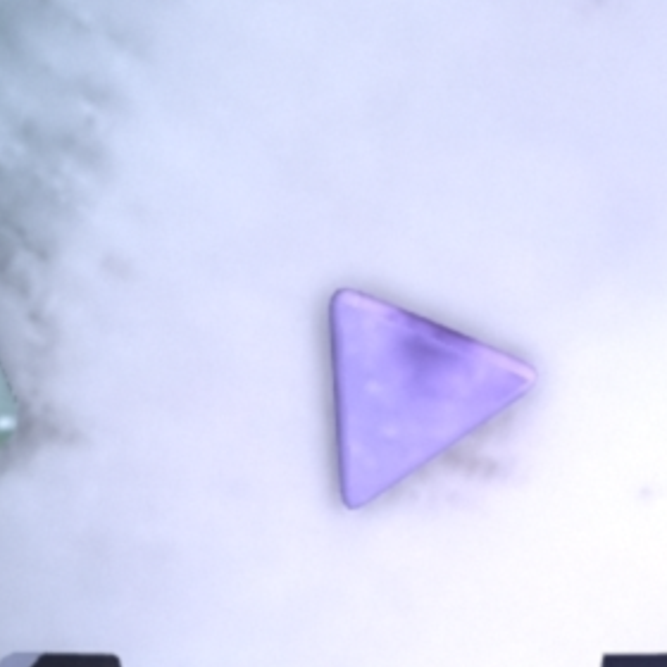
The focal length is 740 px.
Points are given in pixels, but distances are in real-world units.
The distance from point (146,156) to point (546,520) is 137mm.
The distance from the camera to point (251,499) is 202mm.
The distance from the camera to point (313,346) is 191mm.
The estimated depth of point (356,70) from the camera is 174mm.
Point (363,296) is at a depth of 183mm.
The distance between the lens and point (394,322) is 182mm.
